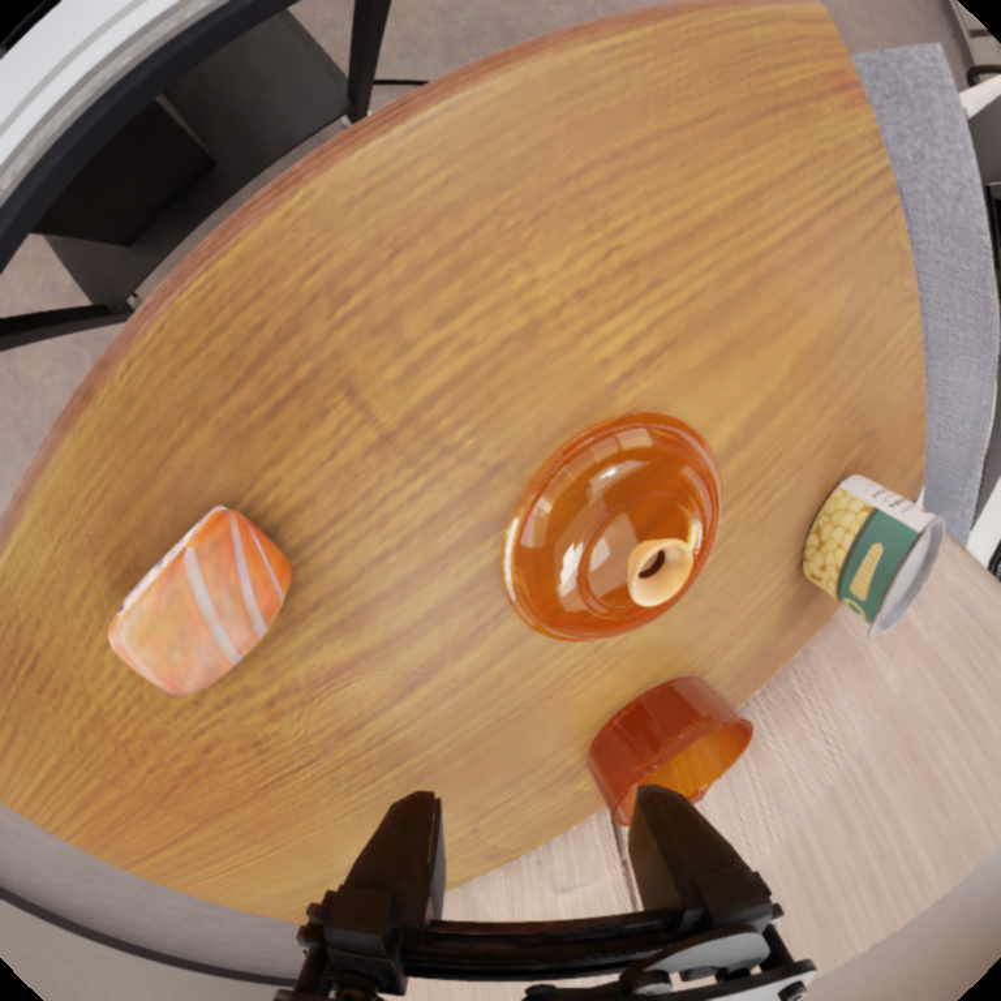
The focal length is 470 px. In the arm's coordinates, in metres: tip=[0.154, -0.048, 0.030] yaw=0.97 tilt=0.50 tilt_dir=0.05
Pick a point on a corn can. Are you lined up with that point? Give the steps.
Corn can: at (860, 531)
Where the gripper would land: (471, 668)
Error right in the picture ≈ 0.180 m
Error up in the picture ≈ 0.037 m
Picture right, in the arm's axes = (cos(yaw), sin(yaw)) = (cos(0.97), sin(0.97)) = (0.565, 0.825)
Picture up, in the arm's axes = (-sin(yaw), cos(yaw)) = (-0.825, 0.565)
Move = error right * picture right + error up * picture up = 0.180 * (0.565, 0.825) + 0.037 * (-0.825, 0.565) = (0.071, 0.169) m
Target = tip + move = (0.154, -0.048) + (0.071, 0.169) = (0.225, 0.121) m
Distance to move = sqrt(0.071^2 + 0.169^2) = 0.183 m
Lined up (within 0.02 m)? 0.183 >= 0.02, so no
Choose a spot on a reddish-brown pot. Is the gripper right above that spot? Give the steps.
Reddish-brown pot: at (683, 710)
Where the gripper would land: (471, 668)
Error right in the picture ≈ 0.092 m
Error up in the picture ≈ -0.042 m
Picture right, in the arm's axes = (cos(yaw), sin(yaw)) = (cos(0.97), sin(0.97)) = (0.565, 0.825)
Picture up, in the arm's axes = (-sin(yaw), cos(yaw)) = (-0.825, 0.565)
Move = error right * picture right + error up * picture up = 0.092 * (0.565, 0.825) + (-0.042) * (-0.825, 0.565) = (0.087, 0.052) m
Target = tip + move = (0.154, -0.048) + (0.087, 0.052) = (0.241, 0.004) m
Distance to move = sqrt(0.087^2 + 0.052^2) = 0.101 m
Lined up (within 0.02 m)? 0.101 >= 0.02, so no
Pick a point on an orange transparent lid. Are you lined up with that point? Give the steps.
Orange transparent lid: at (566, 576)
Where the gripper would land: (471, 668)
Error right in the picture ≈ 0.026 m
Error up in the picture ≈ 0.046 m
Picture right, in the arm's axes = (cos(yaw), sin(yaw)) = (cos(0.97), sin(0.97)) = (0.565, 0.825)
Picture up, in the arm's axes = (-sin(yaw), cos(yaw)) = (-0.825, 0.565)
Move = error right * picture right + error up * picture up = 0.026 * (0.565, 0.825) + 0.046 * (-0.825, 0.565) = (-0.023, 0.047) m
Target = tip + move = (0.154, -0.048) + (-0.023, 0.047) = (0.131, -0.001) m
Distance to move = sqrt((-0.023)^2 + 0.047^2) = 0.052 m
Lined up (within 0.02 m)? 0.052 >= 0.02, so no
